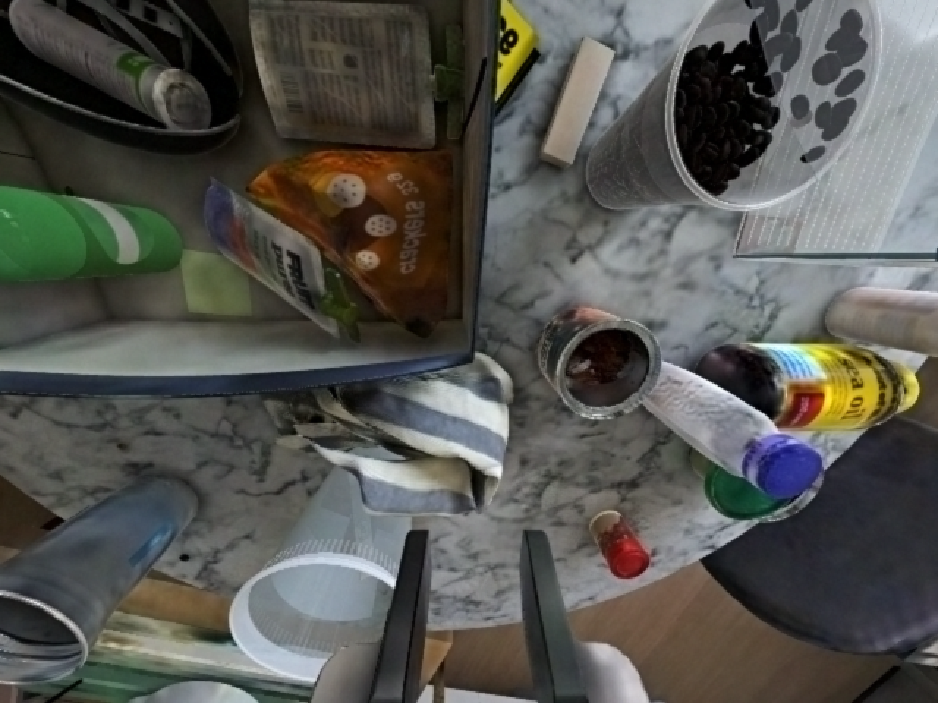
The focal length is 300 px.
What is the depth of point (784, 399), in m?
0.237
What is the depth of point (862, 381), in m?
0.243
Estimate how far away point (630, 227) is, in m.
0.265
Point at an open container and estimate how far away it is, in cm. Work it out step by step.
Pixel: (628, 399)
Edges: (579, 415), (612, 315)
Span in the image = √((612 − 579)² + (415 − 315)²) = 105 px
Real span ≈ 8.6 cm
Depth = focal length × real span ÷ span in the image = 300 × 8.6 ÷ 105 = 24.6 cm
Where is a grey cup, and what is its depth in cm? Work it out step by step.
Pixel: (87, 551)
Edges: (35, 540), (120, 603)
Span in the image = √((120 − 35)² + (603 − 540)²) = 106 px
Real span ≈ 7.8 cm
Depth = focal length × real span ÷ span in the image = 300 × 7.8 ÷ 106 = 22.1 cm
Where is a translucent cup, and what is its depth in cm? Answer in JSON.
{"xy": [814, 104], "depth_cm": 13.6}
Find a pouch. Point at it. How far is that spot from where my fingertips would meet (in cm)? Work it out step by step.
Where the fingertips would meet: pixel (474, 549), depth ≈ 9.6 cm
Pouch: pixel (330, 54), depth ≈ 18.8 cm
Ahead = object depth − fingertip depth = 18.8 − 9.6 = 9.2 cm
Right of the fingertips ≈ -8.9 cm
Down from the fingertips ≈ -25.0 cm
Distance = √(ahead² + right² + down²) = √(9.2² + (-8.9)² + (-25.0)²) = 28.1 cm
